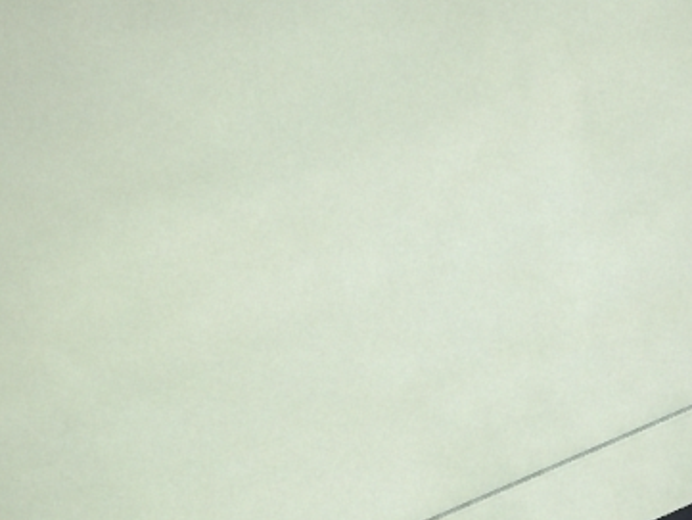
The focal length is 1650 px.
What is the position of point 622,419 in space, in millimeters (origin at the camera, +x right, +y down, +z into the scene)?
(88, 50, 519)

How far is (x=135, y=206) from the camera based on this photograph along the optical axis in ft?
1.202

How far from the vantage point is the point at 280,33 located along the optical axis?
34.3 centimetres

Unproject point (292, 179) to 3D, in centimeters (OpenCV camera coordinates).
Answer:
(-1.2, -1.8, 37.8)

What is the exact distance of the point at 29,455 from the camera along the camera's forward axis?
420 millimetres

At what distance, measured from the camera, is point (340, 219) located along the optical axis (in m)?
0.395

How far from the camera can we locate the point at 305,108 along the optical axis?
36.2 cm

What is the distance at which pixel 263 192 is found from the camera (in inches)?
14.88

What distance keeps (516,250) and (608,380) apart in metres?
0.086

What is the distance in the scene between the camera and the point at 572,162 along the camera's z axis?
1.346 ft

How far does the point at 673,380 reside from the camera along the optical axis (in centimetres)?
51.3

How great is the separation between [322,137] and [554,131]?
6.2 cm

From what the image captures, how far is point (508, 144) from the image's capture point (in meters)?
0.396

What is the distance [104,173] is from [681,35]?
0.139m

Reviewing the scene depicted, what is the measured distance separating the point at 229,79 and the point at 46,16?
0.044 m

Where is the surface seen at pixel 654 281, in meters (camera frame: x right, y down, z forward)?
(0.088, 0.006, 0.465)
